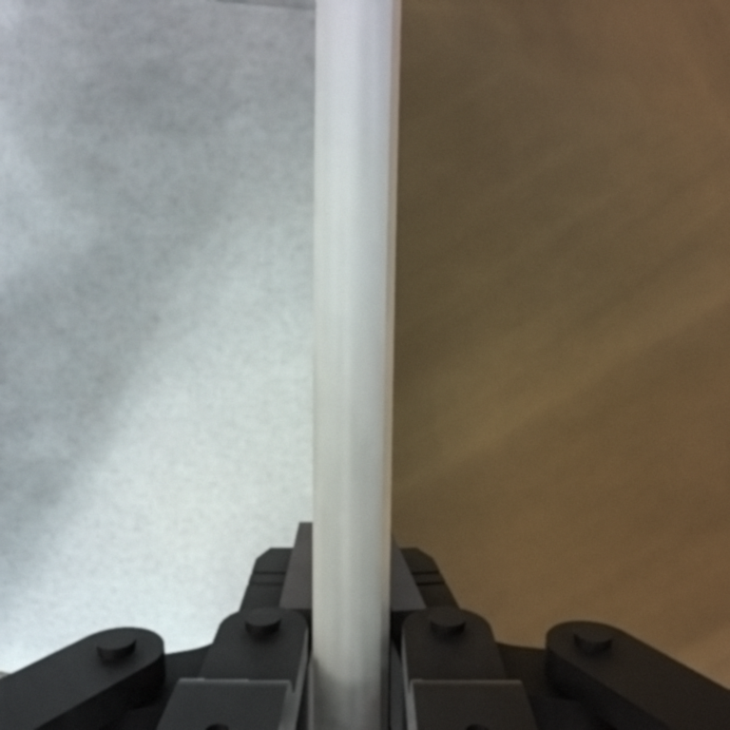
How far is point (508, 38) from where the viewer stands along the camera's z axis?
37.2cm

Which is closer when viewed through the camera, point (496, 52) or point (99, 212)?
point (99, 212)

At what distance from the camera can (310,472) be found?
0.260 metres

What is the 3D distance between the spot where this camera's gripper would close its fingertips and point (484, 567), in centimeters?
24.9

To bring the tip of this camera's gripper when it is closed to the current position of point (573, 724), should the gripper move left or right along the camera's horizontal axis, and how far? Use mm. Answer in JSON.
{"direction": "right", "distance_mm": 29}

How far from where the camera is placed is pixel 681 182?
0.379 meters

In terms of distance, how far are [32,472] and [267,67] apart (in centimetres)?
14.0

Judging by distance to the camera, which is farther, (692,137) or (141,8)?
(692,137)

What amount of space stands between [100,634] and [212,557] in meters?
0.151

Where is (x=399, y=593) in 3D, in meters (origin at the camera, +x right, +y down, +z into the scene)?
(0.005, 0.034, 0.124)

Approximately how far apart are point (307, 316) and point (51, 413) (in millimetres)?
82

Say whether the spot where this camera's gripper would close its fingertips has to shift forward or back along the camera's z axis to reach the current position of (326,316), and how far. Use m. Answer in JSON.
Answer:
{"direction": "back", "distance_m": 0.052}

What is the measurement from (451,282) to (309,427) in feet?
0.474

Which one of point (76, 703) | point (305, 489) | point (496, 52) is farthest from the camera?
point (496, 52)

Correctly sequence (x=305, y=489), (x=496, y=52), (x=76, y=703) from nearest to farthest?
(x=76, y=703), (x=305, y=489), (x=496, y=52)

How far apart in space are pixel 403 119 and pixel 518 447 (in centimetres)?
15.8

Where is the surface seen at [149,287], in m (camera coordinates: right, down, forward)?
(-0.063, -0.023, 0.243)

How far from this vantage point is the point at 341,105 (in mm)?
94

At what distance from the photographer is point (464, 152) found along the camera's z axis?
375 millimetres

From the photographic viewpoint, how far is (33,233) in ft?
0.794

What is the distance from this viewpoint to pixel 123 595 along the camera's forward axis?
0.866 feet

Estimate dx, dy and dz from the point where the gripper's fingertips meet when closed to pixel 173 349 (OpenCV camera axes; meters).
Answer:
(-0.054, -0.045, 0.096)

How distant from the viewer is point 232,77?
0.780 ft

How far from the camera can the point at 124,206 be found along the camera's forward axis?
0.240m

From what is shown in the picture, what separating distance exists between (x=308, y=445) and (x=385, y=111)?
173 mm

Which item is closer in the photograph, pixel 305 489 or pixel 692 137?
pixel 305 489

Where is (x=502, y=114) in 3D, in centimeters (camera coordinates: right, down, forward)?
(6.2, -11.3, 37.4)
